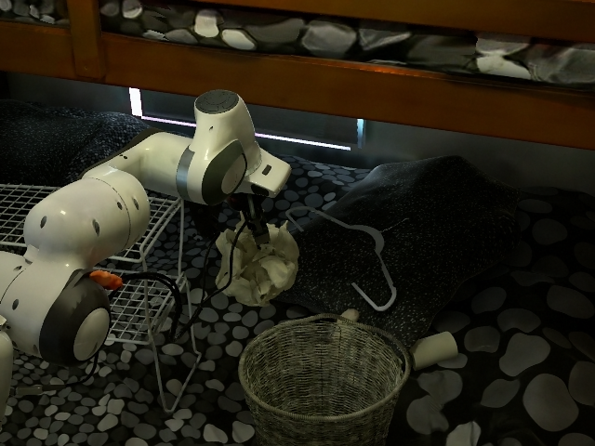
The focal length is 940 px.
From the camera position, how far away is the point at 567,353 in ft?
6.22

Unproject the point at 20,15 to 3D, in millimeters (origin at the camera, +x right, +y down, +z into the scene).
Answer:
(-500, -376, 1692)

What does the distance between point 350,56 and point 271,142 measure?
144.2 cm

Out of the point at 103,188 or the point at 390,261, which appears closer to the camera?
the point at 103,188

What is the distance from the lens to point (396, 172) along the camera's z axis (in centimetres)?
246.8

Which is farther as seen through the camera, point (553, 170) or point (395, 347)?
point (553, 170)

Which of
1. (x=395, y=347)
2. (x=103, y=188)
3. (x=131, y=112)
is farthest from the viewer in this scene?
(x=131, y=112)

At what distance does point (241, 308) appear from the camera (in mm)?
2185

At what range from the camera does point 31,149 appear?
2614 mm

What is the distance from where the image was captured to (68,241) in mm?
1147

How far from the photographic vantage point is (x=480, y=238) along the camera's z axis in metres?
2.18

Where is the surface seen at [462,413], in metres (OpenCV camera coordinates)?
(0.325, 0.375, 1.844)

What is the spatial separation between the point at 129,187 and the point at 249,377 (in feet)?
1.70

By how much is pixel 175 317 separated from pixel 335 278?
77.9 centimetres

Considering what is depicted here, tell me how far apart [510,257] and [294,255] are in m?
0.79

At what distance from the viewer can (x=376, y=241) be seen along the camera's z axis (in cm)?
212.7

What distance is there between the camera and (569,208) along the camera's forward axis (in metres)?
2.43
